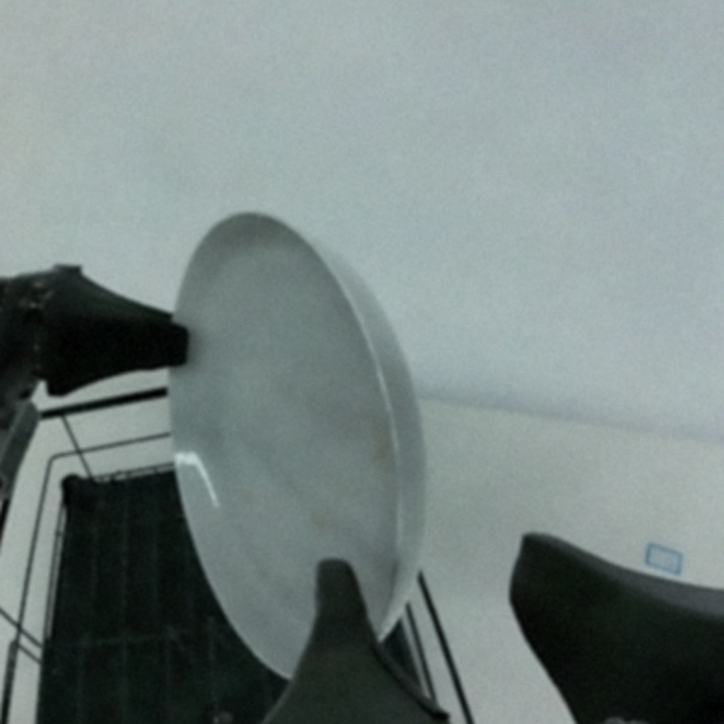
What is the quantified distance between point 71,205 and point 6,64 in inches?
7.66

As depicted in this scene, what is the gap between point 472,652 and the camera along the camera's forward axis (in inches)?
14.82

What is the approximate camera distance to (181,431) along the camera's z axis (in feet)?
0.90

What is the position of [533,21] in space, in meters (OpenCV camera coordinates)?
(0.150, -0.265, 0.359)

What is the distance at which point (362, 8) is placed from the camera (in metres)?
0.38

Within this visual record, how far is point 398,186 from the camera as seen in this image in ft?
1.55

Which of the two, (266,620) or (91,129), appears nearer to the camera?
(266,620)

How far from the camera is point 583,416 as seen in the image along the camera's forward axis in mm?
573

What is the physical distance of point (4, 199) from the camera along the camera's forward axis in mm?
567

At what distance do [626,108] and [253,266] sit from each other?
1.169 ft

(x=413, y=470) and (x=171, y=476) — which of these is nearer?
(x=413, y=470)

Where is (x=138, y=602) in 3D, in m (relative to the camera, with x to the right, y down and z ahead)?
(-0.183, 0.205, 0.395)

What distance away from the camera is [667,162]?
39.6 cm

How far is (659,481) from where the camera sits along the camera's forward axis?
0.51m

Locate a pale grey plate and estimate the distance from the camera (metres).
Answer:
(316, 431), 0.193 metres

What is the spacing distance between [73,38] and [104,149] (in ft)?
0.43

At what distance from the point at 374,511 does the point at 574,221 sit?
0.38 meters
